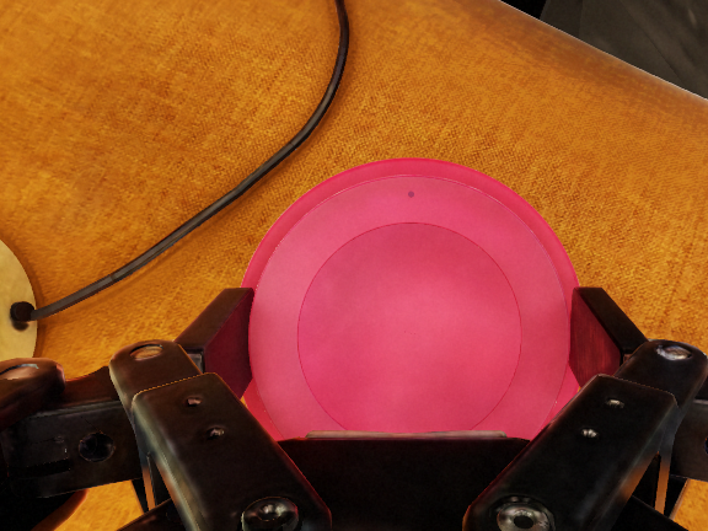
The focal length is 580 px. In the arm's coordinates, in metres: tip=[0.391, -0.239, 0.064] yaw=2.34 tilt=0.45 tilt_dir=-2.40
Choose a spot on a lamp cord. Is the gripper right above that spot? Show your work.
Lamp cord: at (182, 229)
Spot straight below the gripper: (415, 328)
Error right in the picture: about -0.110 m
Error up in the picture: about 0.046 m
Picture right, in the arm's axes = (cos(yaw), sin(yaw)) = (cos(2.34), sin(2.34)) = (-0.696, 0.718)
Picture up, in the arm's axes = (-sin(yaw), cos(yaw)) = (-0.718, -0.696)
Move = error right * picture right + error up * picture up = -0.110 * (-0.696, 0.718) + 0.046 * (-0.718, -0.696) = (0.044, -0.111) m
New position = tip + move = (0.391, -0.239) + (0.044, -0.111) = (0.435, -0.350) m
Length of the move = sqrt(0.044^2 + (-0.111)^2) = 0.119 m
Lined up (within 0.02 m)? 0.119 >= 0.02, so no
